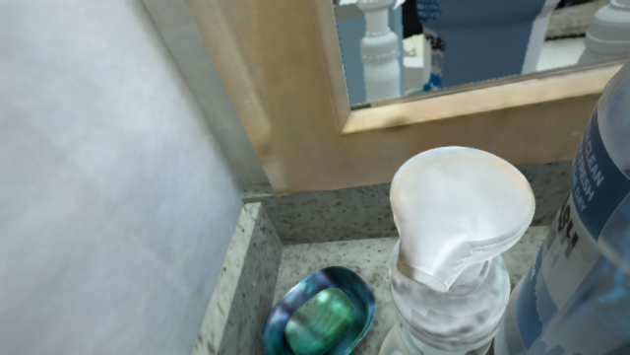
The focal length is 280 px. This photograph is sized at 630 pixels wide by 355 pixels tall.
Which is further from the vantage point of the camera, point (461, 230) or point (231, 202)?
point (231, 202)

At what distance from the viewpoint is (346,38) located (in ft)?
0.602

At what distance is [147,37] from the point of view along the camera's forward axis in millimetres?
179

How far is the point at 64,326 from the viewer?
115 mm

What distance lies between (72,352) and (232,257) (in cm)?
11.6

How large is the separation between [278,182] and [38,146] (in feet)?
0.523

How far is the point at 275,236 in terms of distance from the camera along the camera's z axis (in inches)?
11.56

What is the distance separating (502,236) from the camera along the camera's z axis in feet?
0.213

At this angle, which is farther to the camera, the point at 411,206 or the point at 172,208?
the point at 172,208

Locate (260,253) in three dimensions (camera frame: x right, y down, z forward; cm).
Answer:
(-5.0, 6.9, 25.4)

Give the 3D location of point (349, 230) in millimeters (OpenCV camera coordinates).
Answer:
(36, 54, 288)

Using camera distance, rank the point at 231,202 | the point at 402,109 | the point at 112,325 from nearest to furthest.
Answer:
the point at 112,325, the point at 402,109, the point at 231,202

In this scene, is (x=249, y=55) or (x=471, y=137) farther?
(x=471, y=137)

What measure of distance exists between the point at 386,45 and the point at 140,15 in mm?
158

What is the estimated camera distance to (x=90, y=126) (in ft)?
0.444

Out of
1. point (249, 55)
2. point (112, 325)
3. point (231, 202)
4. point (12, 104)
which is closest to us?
point (12, 104)

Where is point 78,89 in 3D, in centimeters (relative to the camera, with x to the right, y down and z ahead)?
(-11.2, -4.2, 13.2)

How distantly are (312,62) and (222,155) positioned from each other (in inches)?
4.82

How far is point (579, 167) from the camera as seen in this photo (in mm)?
93

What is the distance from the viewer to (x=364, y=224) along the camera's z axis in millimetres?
280

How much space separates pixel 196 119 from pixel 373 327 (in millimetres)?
221

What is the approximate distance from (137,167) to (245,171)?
0.386ft

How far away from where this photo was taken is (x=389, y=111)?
0.205 meters
